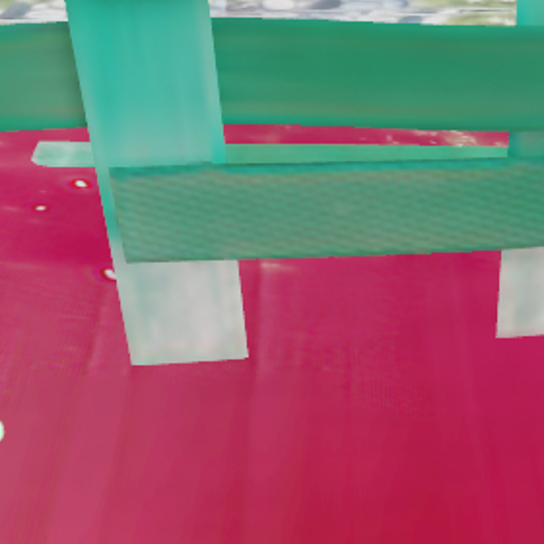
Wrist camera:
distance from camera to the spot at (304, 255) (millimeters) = 191
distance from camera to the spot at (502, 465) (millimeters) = 323
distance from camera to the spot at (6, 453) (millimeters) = 333
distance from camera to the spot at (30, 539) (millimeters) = 309
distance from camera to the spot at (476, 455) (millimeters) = 326
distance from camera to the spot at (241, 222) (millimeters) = 187
